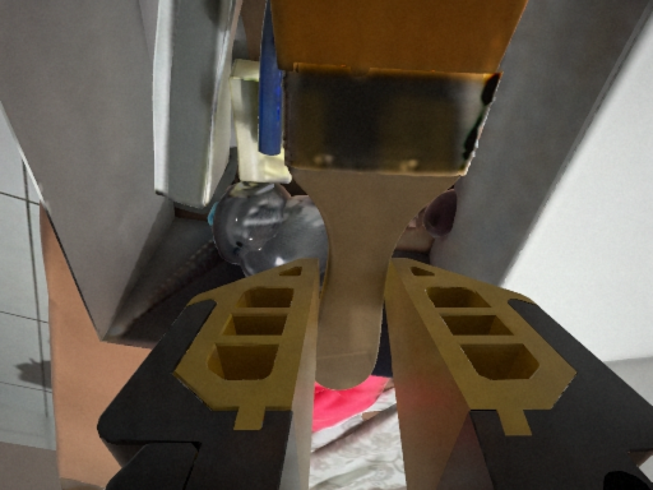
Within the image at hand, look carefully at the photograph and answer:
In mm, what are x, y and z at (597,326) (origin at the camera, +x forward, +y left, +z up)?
(217, -138, -41)

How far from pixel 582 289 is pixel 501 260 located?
44 mm

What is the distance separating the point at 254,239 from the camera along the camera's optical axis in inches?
9.55

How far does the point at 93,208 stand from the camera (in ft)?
0.67

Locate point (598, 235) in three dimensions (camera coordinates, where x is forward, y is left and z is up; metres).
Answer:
(0.163, -0.104, 0.004)

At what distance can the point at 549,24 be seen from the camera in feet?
0.52

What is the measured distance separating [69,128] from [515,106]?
0.621 ft

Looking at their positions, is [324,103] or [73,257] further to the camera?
[73,257]

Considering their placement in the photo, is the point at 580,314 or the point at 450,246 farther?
the point at 450,246

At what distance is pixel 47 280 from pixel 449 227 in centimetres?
35.0

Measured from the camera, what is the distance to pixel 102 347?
426 millimetres

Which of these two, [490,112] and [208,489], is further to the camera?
[490,112]

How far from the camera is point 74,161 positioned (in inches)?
7.29

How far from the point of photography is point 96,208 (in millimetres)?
207

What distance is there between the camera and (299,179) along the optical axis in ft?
0.29

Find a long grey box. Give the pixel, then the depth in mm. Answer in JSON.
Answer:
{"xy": [183, 65], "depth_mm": 187}

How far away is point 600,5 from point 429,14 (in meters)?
0.10

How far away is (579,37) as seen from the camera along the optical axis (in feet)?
0.44
